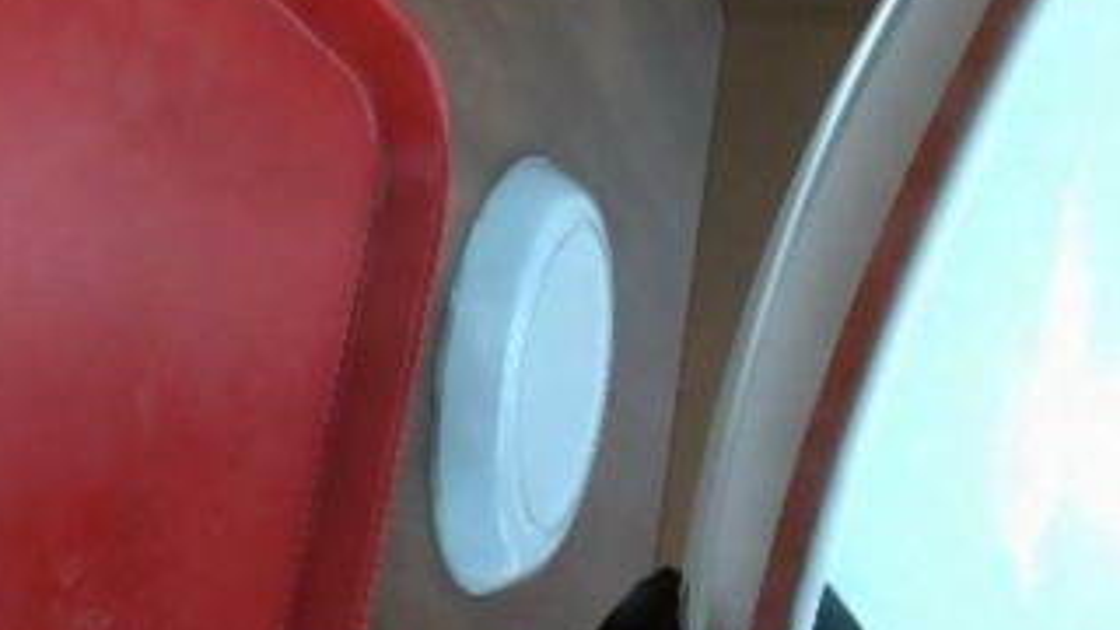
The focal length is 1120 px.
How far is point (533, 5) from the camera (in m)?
0.46
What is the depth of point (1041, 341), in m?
0.11
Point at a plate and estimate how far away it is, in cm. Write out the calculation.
Position in the image: (526, 344)
Edge pixels: (491, 591), (552, 161)
Span in pixels = sqrt((552 - 491)**2 + (591 - 161)**2) = 434 px
Physical span ~ 17.2 cm
Depth = focal length * physical span / span in pixels = 1120 * 17.2 / 434 = 44.4 cm
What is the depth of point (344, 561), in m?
0.31
